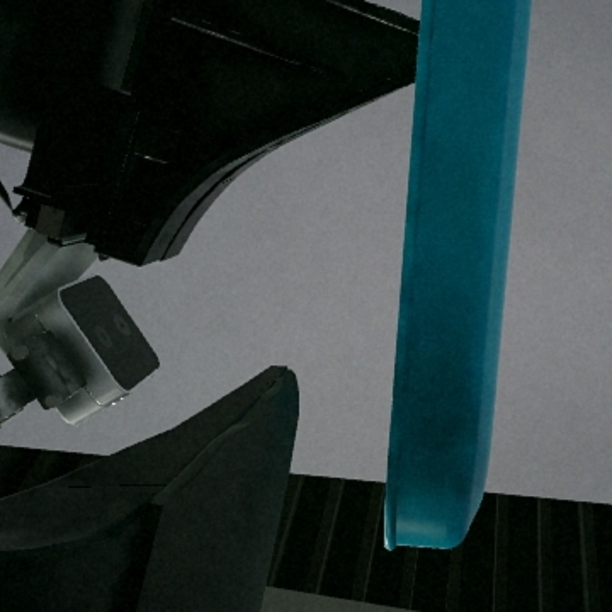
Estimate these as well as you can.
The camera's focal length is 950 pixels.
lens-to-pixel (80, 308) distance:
0.315 meters.
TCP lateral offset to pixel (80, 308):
0.129 meters left.
